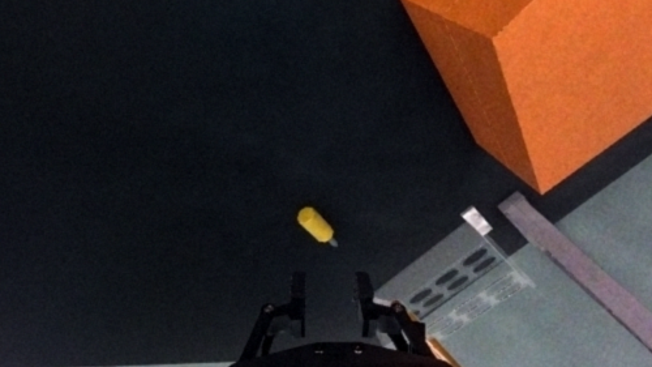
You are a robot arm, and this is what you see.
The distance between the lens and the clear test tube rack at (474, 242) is 356 mm.
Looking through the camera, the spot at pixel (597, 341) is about 383 mm away.
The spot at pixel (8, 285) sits 181 mm from the camera.
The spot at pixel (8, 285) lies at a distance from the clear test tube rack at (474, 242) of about 403 mm.
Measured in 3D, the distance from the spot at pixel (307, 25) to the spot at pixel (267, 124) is 54 mm.
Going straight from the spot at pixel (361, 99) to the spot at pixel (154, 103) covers 113 mm.
